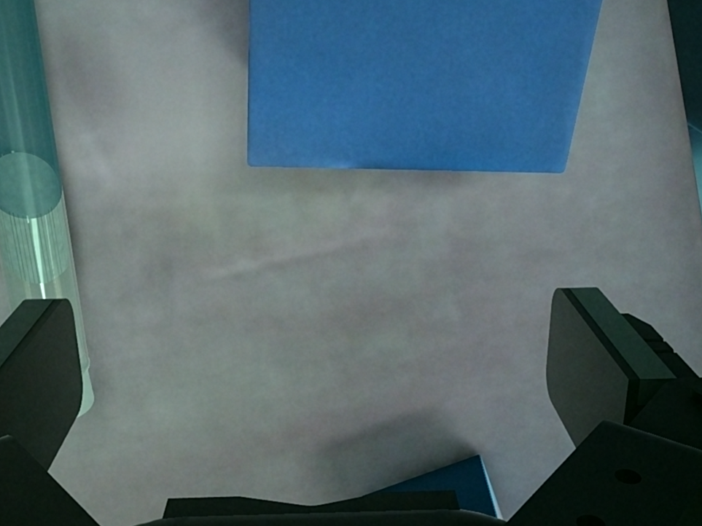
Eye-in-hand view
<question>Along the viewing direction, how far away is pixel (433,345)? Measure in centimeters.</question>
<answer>About 27.6 centimeters</answer>
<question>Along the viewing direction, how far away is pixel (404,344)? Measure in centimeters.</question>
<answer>About 27.5 centimeters</answer>
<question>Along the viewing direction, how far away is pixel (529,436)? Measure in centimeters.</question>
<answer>About 29.7 centimeters</answer>
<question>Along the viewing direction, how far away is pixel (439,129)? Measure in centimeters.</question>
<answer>About 16.8 centimeters</answer>
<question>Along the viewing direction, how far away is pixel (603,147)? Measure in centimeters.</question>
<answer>About 24.9 centimeters</answer>
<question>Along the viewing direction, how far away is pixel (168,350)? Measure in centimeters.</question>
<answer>About 26.9 centimeters</answer>
